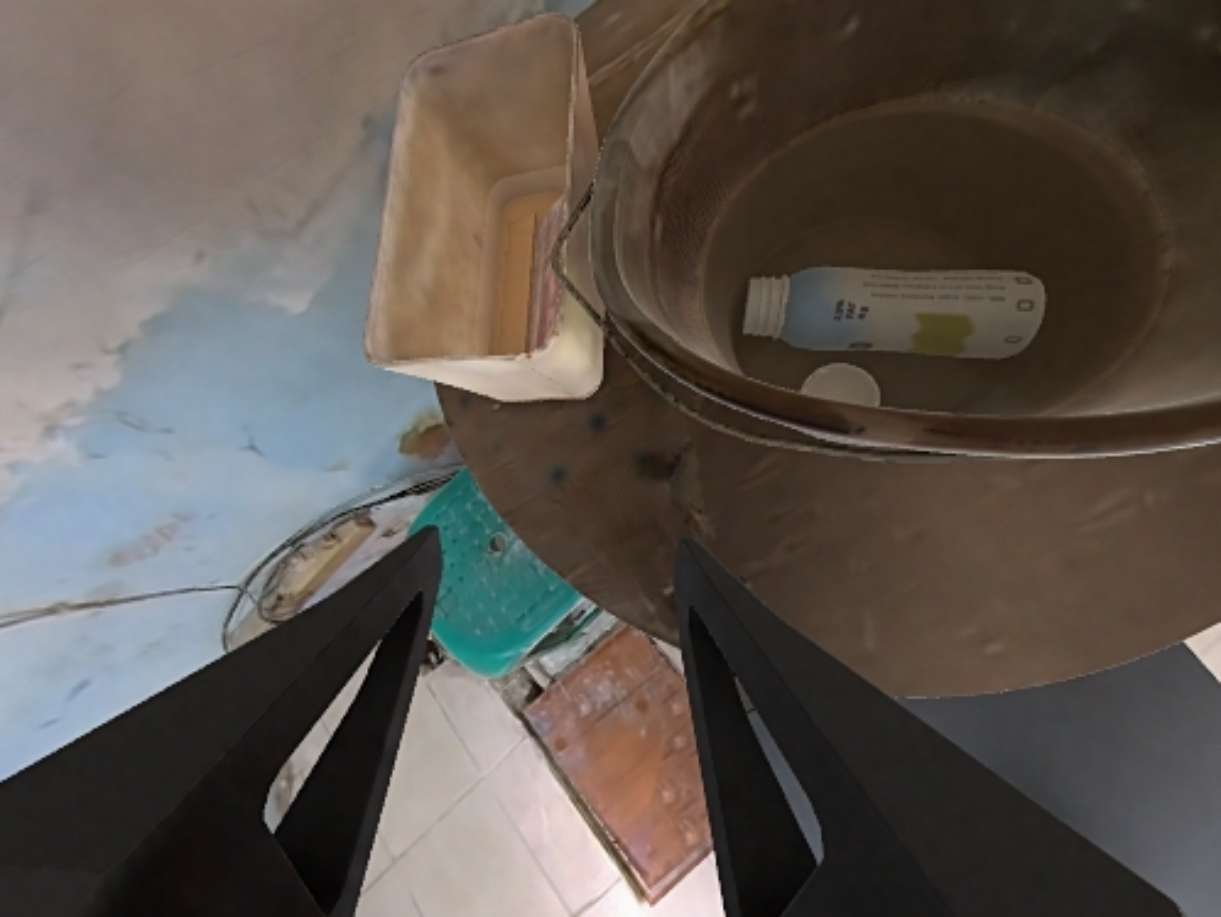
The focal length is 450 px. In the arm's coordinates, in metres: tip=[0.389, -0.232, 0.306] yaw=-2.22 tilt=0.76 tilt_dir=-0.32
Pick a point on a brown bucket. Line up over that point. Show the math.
Brown bucket: pixel (844, 165)
Going straight down, the gripper lands at: (656, 530)
Offset right in the picture ≈ 0.106 m
Offset up in the picture ≈ 0.194 m
Picture right, in the arm's axes = (cos(yaw), sin(yaw)) = (cos(-2.22), sin(-2.22)) = (-0.605, -0.797)
Picture up, in the arm's axes = (-sin(yaw), cos(yaw)) = (0.797, -0.605)
Move = offset right * picture right + offset up * picture up = 0.106 * (-0.605, -0.797) + 0.194 * (0.797, -0.605) = (0.090, -0.202) m
New position = tip + move = (0.389, -0.232) + (0.090, -0.202) = (0.479, -0.434) m
Distance to move = sqrt(0.090^2 + (-0.202)^2) = 0.221 m
Lined up before the move (within 0.02 m)? 0.221 >= 0.02, so no
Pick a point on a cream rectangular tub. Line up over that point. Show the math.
Cream rectangular tub: pixel (469, 114)
Going straight down, the gripper lands at: (656, 530)
Offset right in the picture ≈ -0.116 m
Offset up in the picture ≈ 0.275 m
Picture right, in the arm's axes = (cos(yaw), sin(yaw)) = (cos(-2.22), sin(-2.22)) = (-0.605, -0.797)
Picture up, in the arm's axes = (-sin(yaw), cos(yaw)) = (0.797, -0.605)
Move = offset right * picture right + offset up * picture up = -0.116 * (-0.605, -0.797) + 0.275 * (0.797, -0.605) = (0.289, -0.074) m
New position = tip + move = (0.389, -0.232) + (0.289, -0.074) = (0.678, -0.306) m
Distance to move = sqrt(0.289^2 + (-0.074)^2) = 0.298 m
Lined up before the move (within 0.02 m)? 0.298 >= 0.02, so no
